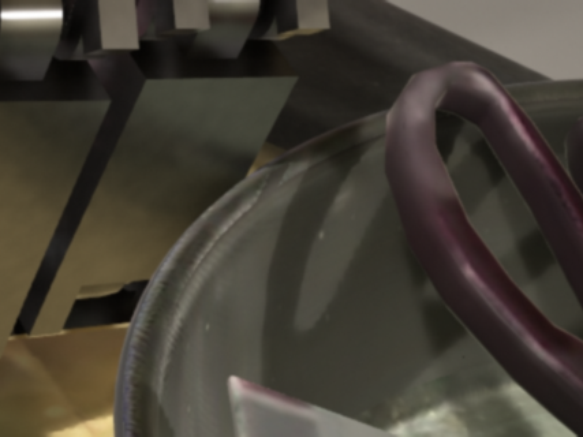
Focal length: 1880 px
Which has the lower depth value, the spot at (478, 178) or the spot at (195, 0)? Reply in plain English. Between the spot at (478, 178) and the spot at (195, 0), the one that comes first in depth is the spot at (195, 0).
Let me know the depth of the dark scissors at (578, 197). Reply in plain English. The dark scissors at (578, 197) lies at roughly 34.6 centimetres from the camera.
Can you measure the spot at (503, 236) to the spot at (44, 388)? Reply in plain English. A straight line from the spot at (503, 236) to the spot at (44, 388) would be 9.7 centimetres long.
